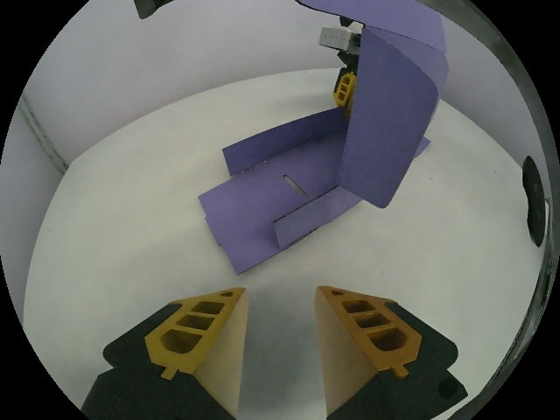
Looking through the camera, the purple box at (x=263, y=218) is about 16.8 centimetres away.
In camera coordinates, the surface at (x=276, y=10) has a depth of 32.1 centimetres.
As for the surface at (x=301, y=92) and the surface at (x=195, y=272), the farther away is the surface at (x=301, y=92).
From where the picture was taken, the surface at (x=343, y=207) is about 15.8 centimetres away.
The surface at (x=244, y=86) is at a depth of 40.4 centimetres.
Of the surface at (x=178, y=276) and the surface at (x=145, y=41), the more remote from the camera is the surface at (x=145, y=41).
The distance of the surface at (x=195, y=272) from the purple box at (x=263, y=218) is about 7.5 centimetres.
